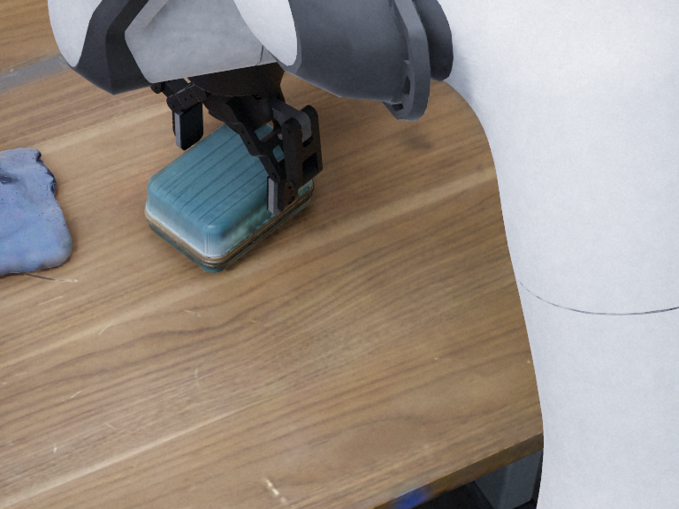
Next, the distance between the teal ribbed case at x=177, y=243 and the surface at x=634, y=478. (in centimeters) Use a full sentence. The distance of the teal ribbed case at x=177, y=243 from the surface at x=634, y=478 is about 69.2 cm.
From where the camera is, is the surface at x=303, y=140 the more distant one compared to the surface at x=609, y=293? Yes
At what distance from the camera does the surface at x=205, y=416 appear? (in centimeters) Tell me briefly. The depth of the surface at x=205, y=416 is 126.1 cm.
